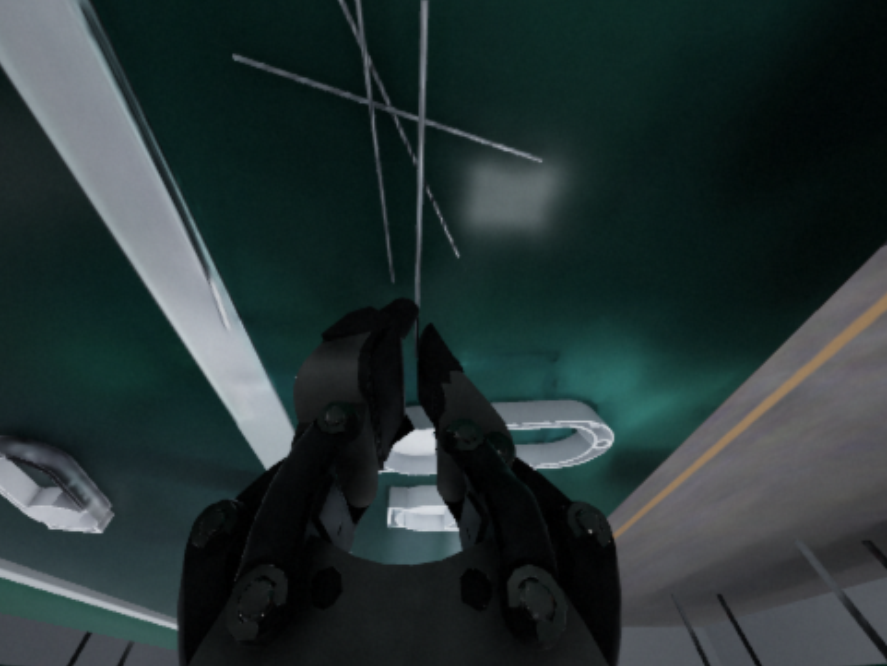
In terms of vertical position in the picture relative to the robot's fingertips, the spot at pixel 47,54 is further up.
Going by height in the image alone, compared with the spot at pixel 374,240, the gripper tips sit lower.
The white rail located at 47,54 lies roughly 15 cm from the fingertips.
